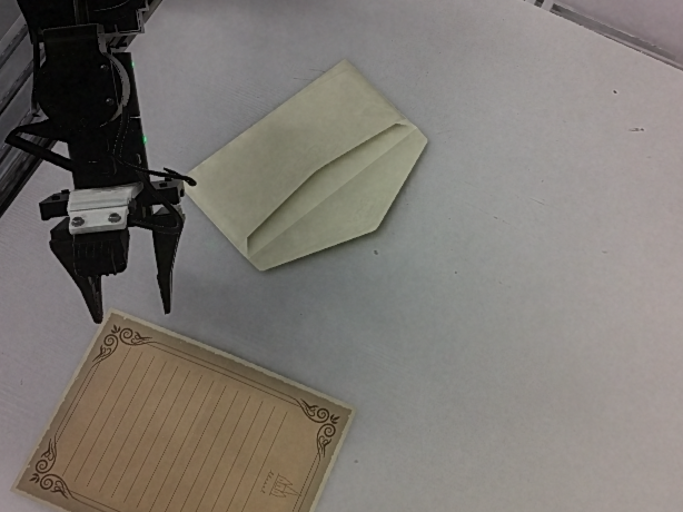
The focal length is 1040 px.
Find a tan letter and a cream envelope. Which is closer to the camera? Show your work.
Tan letter: pixel (151, 396), depth ≈ 92.5 cm
Cream envelope: pixel (315, 161), depth ≈ 102.8 cm
Comparison: 92.5 < 102.8
Answer: tan letter
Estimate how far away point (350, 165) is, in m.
1.03
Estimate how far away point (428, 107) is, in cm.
106.8
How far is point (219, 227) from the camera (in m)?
1.00
